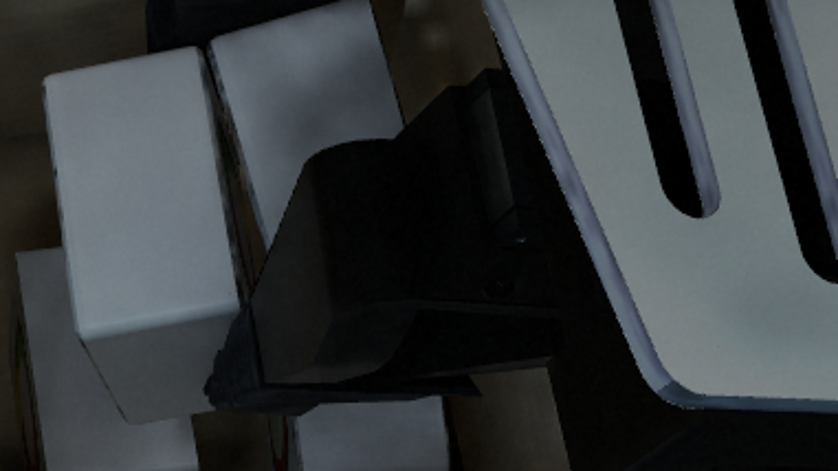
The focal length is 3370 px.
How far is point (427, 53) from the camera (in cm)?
49.6
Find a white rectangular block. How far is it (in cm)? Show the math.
Position in the image: (168, 329)
Endpoints: (125, 59), (184, 415)
Span in the image = √((184 − 125)² + (415 − 59)²) = 361 px
Real span ≈ 4.9 cm
Distance from the camera = focal length × real span ÷ span in the image = 3370 × 4.9 ÷ 361 = 45.7 cm
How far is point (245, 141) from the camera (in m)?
0.426
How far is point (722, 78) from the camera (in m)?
0.334
